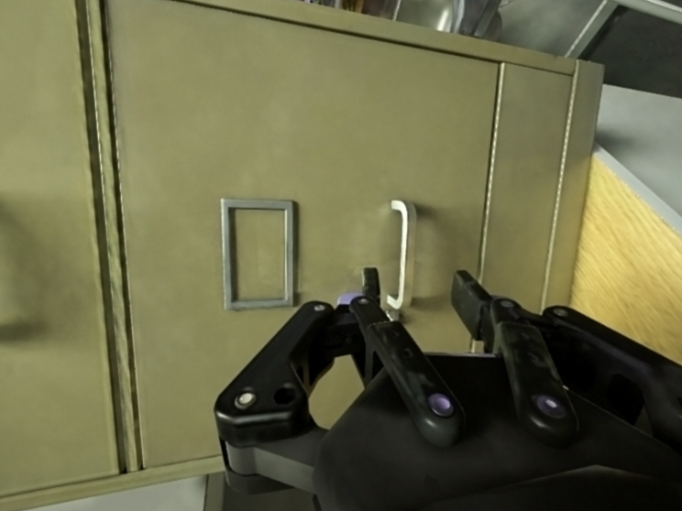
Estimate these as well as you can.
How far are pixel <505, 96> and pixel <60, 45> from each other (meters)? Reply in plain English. Pixel <60, 45> lies at a distance from pixel <505, 96> of about 0.336m.
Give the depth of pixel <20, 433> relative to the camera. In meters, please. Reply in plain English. The distance between the lens and pixel <20, 433> is 0.220m.
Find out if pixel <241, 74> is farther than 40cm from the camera no
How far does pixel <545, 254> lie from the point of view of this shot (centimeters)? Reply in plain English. From the viewpoint of this photo, pixel <545, 254> is 30.3cm away.
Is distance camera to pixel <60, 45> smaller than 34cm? yes
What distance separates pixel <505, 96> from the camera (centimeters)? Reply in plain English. The range from the camera to pixel <505, 96> is 25.6cm.
